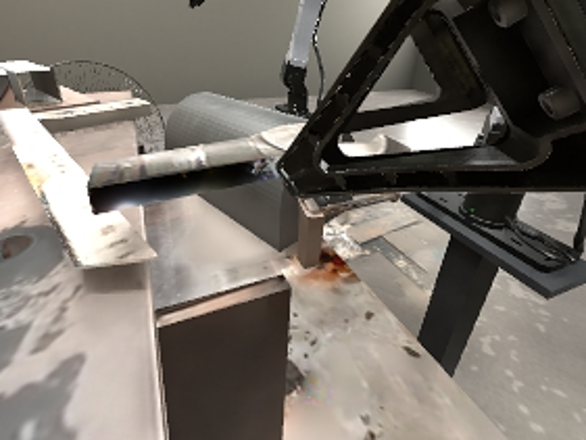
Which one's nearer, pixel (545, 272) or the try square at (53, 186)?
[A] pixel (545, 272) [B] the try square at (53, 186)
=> B
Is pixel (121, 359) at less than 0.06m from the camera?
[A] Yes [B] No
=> B
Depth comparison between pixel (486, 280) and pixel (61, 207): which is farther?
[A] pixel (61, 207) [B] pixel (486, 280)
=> B
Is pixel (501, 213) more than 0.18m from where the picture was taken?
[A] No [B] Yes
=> B
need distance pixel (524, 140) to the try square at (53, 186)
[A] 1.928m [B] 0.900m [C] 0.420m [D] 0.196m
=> D
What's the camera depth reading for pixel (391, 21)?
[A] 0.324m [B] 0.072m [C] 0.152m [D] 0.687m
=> B
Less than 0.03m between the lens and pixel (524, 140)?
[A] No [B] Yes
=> A
